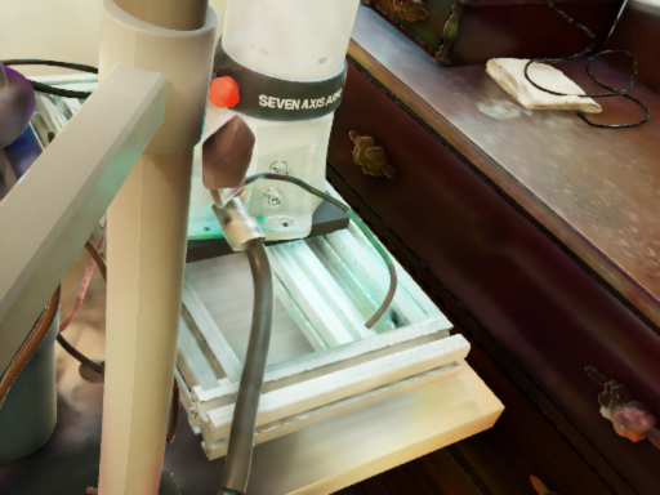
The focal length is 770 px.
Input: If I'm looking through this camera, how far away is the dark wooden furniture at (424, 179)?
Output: About 1080 millimeters.
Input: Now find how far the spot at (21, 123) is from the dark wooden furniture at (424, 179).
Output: About 693 millimeters.
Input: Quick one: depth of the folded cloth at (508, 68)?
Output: About 1121 millimeters.
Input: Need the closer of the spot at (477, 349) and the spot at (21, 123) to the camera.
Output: The spot at (21, 123).
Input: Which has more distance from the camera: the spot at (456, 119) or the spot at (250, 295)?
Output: The spot at (456, 119).
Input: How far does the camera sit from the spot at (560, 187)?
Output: About 934 millimeters.
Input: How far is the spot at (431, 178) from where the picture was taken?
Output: About 1068 millimeters.
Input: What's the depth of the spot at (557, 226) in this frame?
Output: About 877 millimeters.
